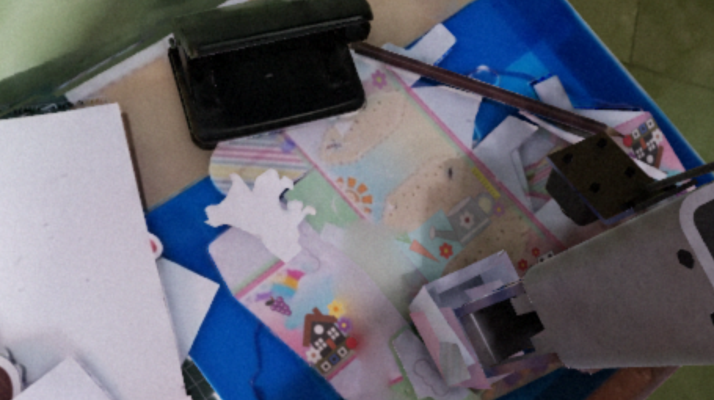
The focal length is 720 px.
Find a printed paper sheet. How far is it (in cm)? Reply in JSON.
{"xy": [331, 316], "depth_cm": 40.7}
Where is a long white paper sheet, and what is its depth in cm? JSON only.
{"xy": [57, 229], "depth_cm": 37.7}
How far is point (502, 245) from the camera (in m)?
0.429
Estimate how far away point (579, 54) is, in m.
0.482
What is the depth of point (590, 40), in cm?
48.6
